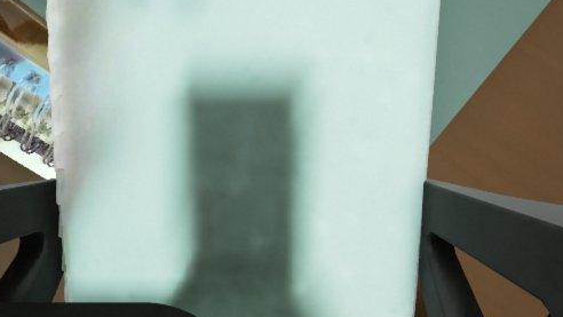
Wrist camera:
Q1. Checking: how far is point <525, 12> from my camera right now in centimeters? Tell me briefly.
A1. Approximately 14 centimetres.

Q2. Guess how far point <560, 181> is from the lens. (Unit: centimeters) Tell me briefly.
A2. Estimated at 20 centimetres.

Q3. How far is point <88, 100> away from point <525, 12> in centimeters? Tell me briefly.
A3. Estimated: 12 centimetres.

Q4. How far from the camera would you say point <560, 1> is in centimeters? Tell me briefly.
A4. Estimated at 19 centimetres.

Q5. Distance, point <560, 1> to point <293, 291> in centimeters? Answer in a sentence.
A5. It comes to 17 centimetres.

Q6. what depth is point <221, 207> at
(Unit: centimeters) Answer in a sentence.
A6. I'd estimate 11 centimetres.

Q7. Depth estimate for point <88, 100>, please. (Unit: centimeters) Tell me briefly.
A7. Estimated at 10 centimetres.

